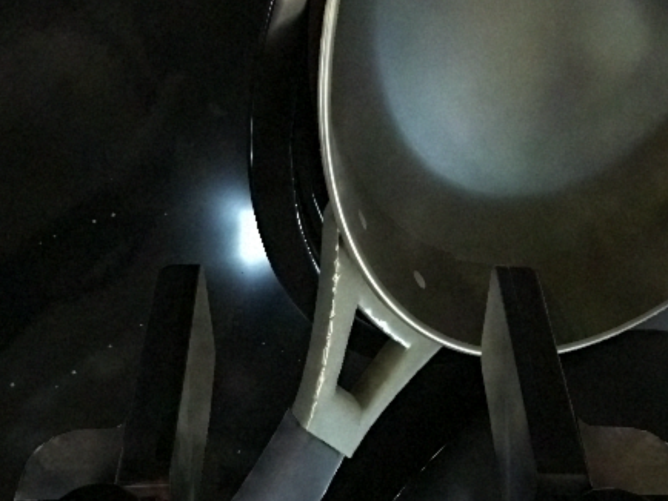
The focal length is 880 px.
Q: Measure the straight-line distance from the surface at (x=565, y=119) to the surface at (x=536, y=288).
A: approx 15.7 centimeters
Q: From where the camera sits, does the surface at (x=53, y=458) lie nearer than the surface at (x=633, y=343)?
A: yes
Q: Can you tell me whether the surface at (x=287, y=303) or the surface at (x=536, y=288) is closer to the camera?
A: The surface at (x=536, y=288).
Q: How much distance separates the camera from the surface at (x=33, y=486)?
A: Roughly 10.5 centimeters.
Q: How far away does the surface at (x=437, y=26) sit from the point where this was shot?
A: Its depth is about 22.4 centimeters.
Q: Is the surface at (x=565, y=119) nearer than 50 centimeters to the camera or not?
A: yes
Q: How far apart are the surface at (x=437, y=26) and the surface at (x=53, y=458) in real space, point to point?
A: 15.5 centimeters
